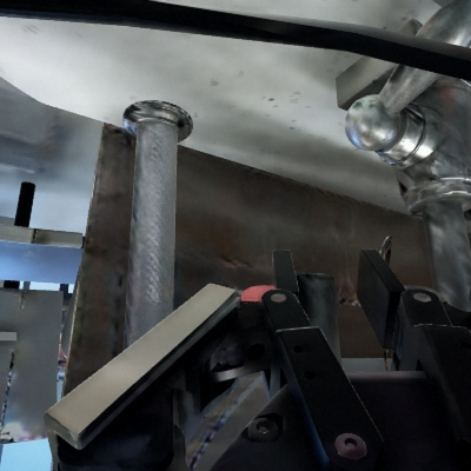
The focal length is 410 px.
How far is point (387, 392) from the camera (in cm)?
8.7
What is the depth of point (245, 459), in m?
0.073
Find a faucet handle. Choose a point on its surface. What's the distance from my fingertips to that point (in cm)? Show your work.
Where the fingertips would meet: pixel (323, 267), depth ≈ 16.8 cm
Faucet handle: pixel (379, 128), depth ≈ 18.6 cm
Ahead = object depth - fingertip depth = 18.6 - 16.8 = 1.8 cm
Right of the fingertips ≈ 2.8 cm
Down from the fingertips ≈ -6.1 cm
Straight-line distance = √(ahead² + right² + down²) = √(1.8² + 2.8² + (-6.1)²) = 6.9 cm
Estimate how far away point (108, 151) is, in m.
0.262
